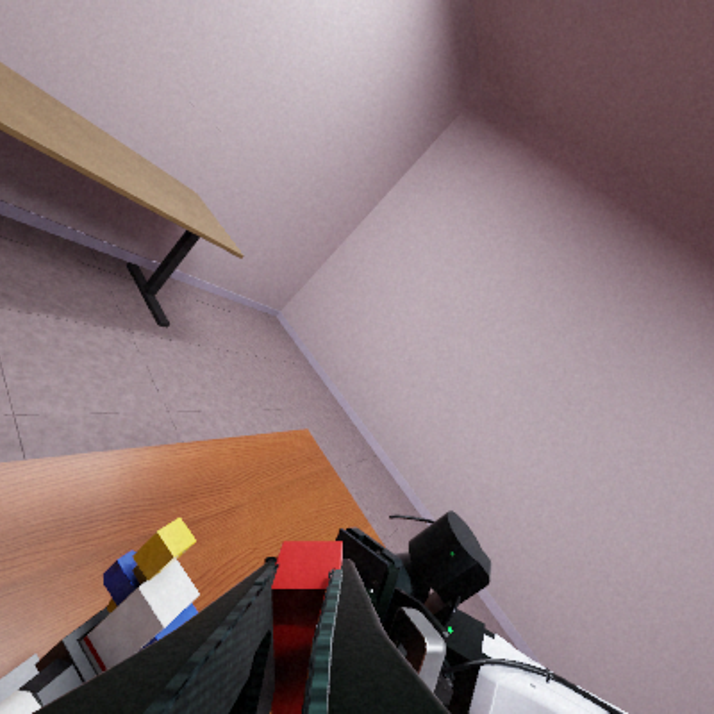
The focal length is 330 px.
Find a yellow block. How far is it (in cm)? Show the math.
Pixel: (165, 550)
Endpoints: (135, 574), (187, 526)
Size in pixels = sqrt((187 - 135)**2 + (574 - 526)**2) = 71 px
Actual size ~ 3.9 cm
Depth = focal length * actual size / size in pixels = 330 * 3.9 / 71 = 18.1 cm
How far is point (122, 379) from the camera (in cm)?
168.5
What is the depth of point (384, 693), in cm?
3.4
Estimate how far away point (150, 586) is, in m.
0.175
